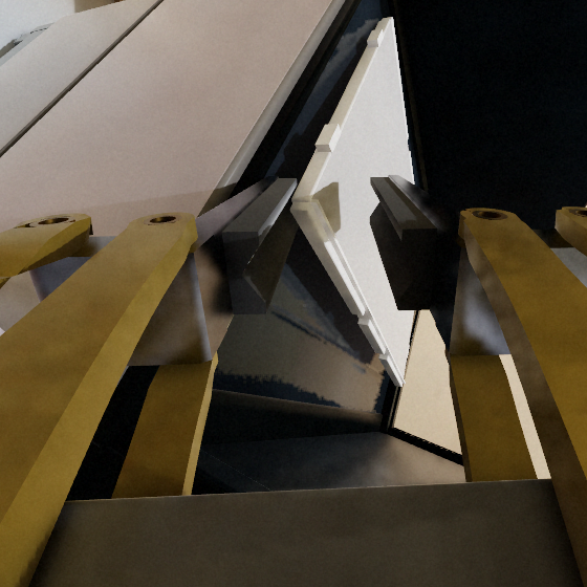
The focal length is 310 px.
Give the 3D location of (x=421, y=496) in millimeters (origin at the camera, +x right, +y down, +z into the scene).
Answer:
(8, 11, 20)

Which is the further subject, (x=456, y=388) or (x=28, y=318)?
(x=456, y=388)

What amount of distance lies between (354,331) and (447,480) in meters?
0.118

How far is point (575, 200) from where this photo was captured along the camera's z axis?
0.927ft

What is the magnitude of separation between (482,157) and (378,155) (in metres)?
0.197

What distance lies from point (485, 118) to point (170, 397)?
0.326 metres

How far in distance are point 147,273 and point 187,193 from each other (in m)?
0.102

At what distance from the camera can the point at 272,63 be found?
142 mm

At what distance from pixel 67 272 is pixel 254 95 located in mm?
120

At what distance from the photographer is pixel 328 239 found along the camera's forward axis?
133 mm

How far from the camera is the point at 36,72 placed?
0.959 ft

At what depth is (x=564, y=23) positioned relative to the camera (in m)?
0.145

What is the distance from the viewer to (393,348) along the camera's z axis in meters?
0.284

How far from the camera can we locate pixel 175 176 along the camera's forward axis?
0.451 ft

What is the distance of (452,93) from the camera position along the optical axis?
0.755ft

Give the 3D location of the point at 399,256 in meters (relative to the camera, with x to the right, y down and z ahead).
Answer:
(0.030, -0.012, 0.080)

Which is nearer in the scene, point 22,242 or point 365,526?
point 365,526

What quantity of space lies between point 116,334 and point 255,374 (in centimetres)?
13.3

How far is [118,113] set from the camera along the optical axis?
0.187m

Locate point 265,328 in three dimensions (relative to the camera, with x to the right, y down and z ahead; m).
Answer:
(-0.009, 0.011, 0.157)
